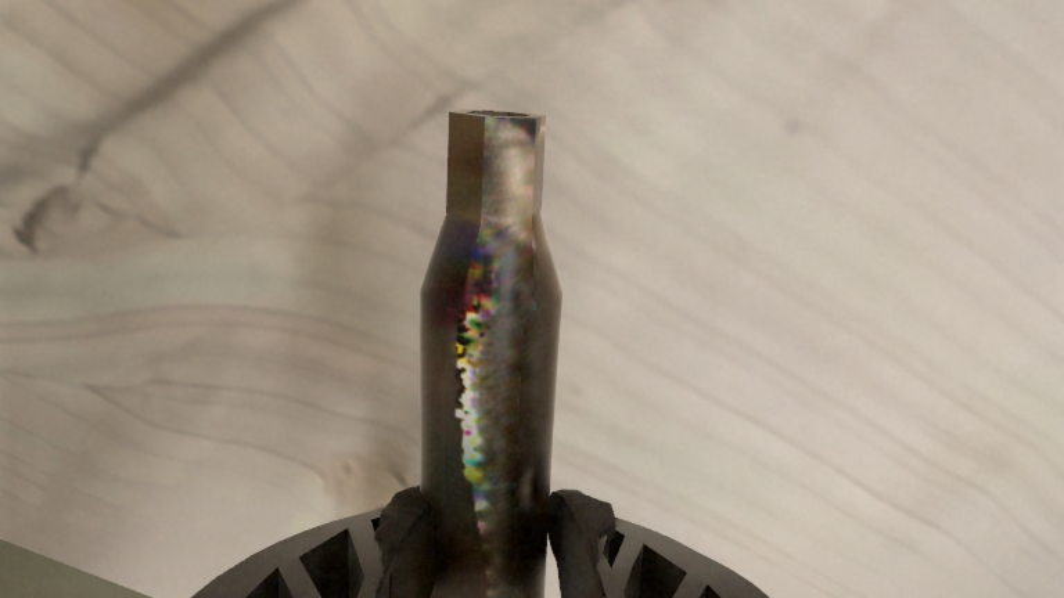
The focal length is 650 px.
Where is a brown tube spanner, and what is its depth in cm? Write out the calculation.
Pixel: (500, 483)
Opposite edges: (420, 353), (558, 353)
Size in pixels = 558 − 420 = 138 px
True size ≈ 1.9 cm
Depth = focal length × true size / size in pixels = 650 × 1.9 / 138 = 8.9 cm
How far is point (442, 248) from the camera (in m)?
0.09
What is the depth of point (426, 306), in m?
0.09
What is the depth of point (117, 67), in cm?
15.5
